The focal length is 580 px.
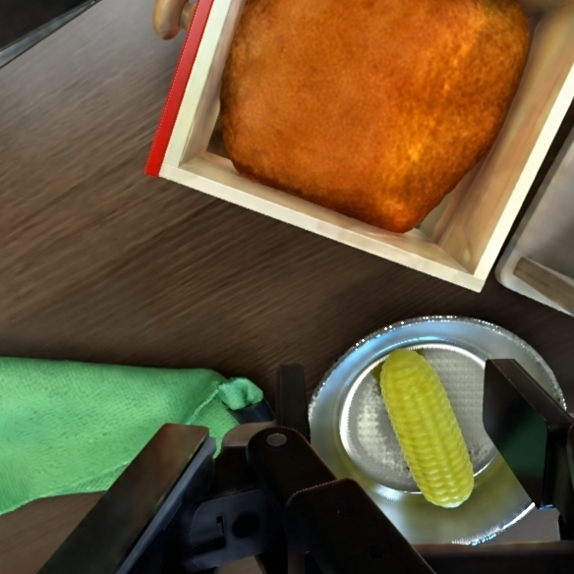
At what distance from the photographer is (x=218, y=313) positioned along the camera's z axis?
31.1 cm

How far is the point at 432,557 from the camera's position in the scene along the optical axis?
91mm

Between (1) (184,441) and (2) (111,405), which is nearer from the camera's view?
(1) (184,441)

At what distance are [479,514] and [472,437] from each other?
41mm

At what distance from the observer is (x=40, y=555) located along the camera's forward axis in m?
0.355

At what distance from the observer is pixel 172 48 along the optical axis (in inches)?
10.68

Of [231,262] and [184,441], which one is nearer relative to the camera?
[184,441]

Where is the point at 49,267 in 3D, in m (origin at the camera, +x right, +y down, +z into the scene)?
(-0.124, -0.011, 0.302)

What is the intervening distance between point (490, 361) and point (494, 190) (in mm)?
86

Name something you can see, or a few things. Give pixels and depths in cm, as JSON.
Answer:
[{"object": "yellow corn cob", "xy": [430, 444], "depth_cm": 29.8}]

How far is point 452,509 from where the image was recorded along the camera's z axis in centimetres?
33.7

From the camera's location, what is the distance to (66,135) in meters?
0.282

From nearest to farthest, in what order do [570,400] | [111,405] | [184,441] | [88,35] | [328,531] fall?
1. [328,531]
2. [184,441]
3. [88,35]
4. [111,405]
5. [570,400]

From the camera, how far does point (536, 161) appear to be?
202mm

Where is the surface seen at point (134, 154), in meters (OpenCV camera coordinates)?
(-0.076, -0.066, 0.286)

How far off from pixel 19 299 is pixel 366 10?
8.82 inches

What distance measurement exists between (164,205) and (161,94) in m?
0.054

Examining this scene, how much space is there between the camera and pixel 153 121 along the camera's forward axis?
11.06 inches
